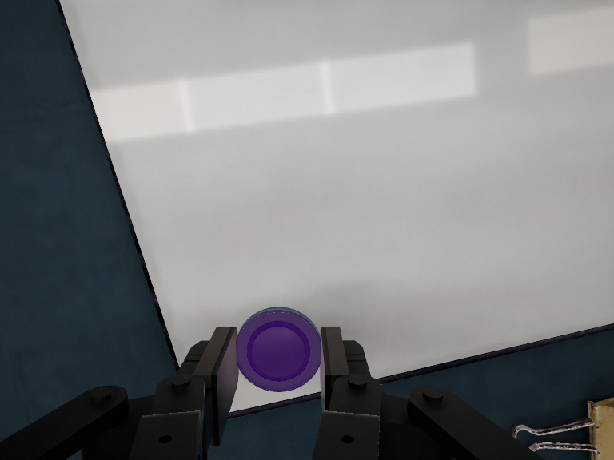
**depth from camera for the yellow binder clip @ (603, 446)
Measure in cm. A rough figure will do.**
22 cm

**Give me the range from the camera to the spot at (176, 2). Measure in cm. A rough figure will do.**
19 cm

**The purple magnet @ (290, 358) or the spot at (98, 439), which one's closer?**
The spot at (98, 439)

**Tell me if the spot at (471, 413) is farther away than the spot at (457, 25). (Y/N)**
N

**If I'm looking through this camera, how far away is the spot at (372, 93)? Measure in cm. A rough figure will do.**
20 cm

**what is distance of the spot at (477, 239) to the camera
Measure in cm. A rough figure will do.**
21 cm

